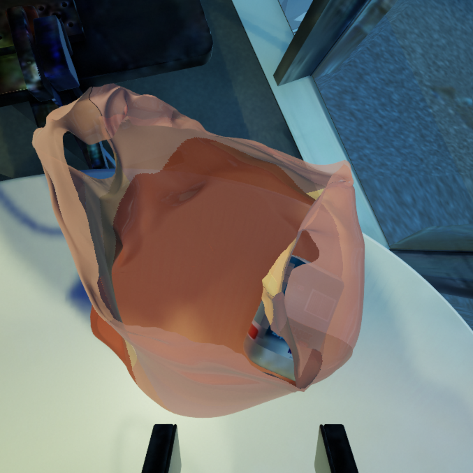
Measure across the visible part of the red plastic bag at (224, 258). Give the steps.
True size: about 21.4 cm
Edge pixels: (177, 110), (269, 400)
Size in the image = sqrt((269 - 177)^2 + (400 - 110)^2) = 304 px
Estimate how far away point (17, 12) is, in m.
0.32
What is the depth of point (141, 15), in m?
0.38
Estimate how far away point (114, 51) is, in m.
0.37
